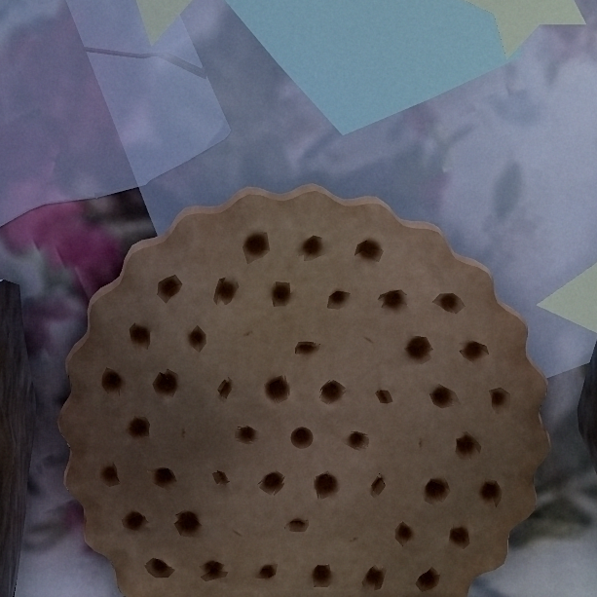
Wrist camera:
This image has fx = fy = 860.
- Straight-line distance, gripper fingertips to the surface at x=342, y=272 (mm)? Reply in plain English.
- The gap is 8 millimeters.
